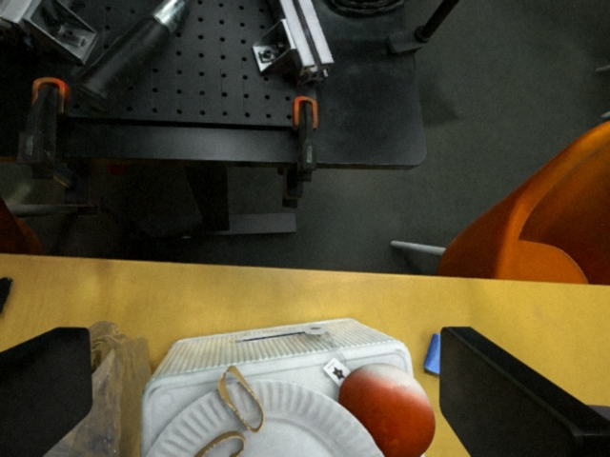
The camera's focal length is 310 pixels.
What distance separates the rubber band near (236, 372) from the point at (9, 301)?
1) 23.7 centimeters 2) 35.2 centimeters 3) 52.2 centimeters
2
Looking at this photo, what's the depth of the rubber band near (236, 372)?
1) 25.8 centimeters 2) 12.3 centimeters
1
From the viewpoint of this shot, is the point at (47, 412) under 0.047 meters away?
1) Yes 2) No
2
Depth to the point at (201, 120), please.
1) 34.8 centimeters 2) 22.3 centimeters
1
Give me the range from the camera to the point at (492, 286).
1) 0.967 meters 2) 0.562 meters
2
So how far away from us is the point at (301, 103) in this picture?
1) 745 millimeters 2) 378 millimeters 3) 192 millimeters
2
